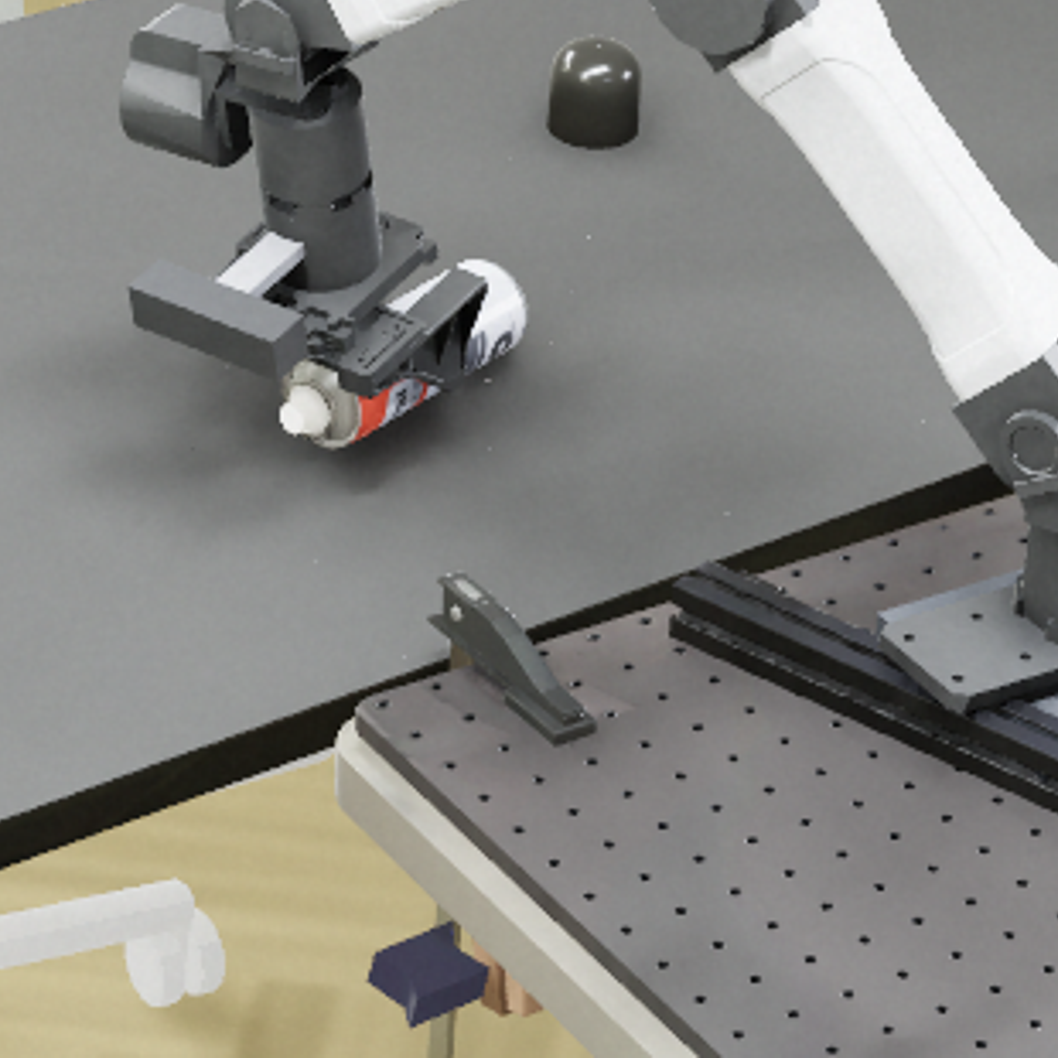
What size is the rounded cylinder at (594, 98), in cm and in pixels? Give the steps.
Actual size ≈ 6.4 cm
Edge pixels: (590, 149), (599, 38)
Apparent size = sqrt((599 - 590)^2 + (149 - 38)^2) = 111 px
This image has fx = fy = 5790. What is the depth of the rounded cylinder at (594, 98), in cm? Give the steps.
Distance from the camera = focal length * actual size / apparent size = 5790 * 6.4 / 111 = 333.8 cm
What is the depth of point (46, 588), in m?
2.843
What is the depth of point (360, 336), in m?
2.907
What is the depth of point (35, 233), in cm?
315.1
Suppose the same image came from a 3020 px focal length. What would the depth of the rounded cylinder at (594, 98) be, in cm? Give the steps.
Distance from the camera = focal length * actual size / apparent size = 3020 * 6.4 / 111 = 174.1 cm
